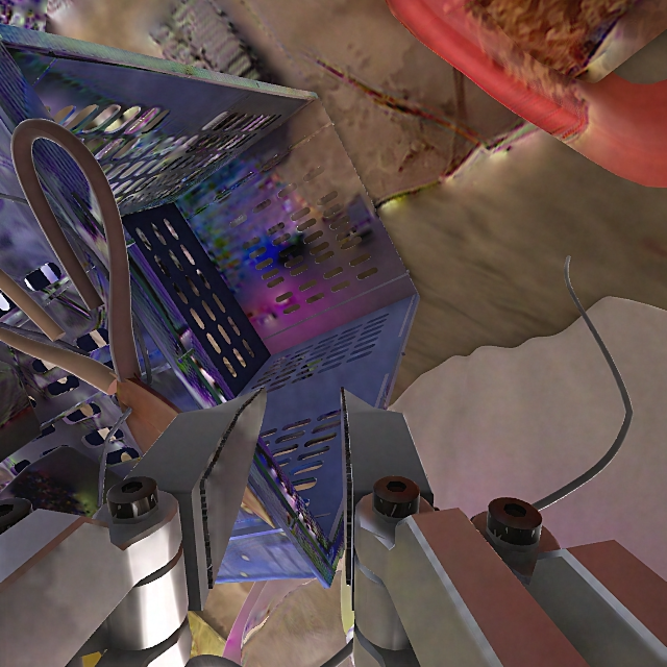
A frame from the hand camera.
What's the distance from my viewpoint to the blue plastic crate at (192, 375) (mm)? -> 206 mm from the camera.
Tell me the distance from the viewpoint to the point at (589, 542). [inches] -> I'd say 10.3 in.
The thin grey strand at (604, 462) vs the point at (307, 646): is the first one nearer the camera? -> Yes.
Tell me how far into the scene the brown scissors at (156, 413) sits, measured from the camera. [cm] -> I'd estimate 20.6 cm.
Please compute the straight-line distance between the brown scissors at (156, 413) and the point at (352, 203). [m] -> ~0.445 m
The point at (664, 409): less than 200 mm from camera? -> No.
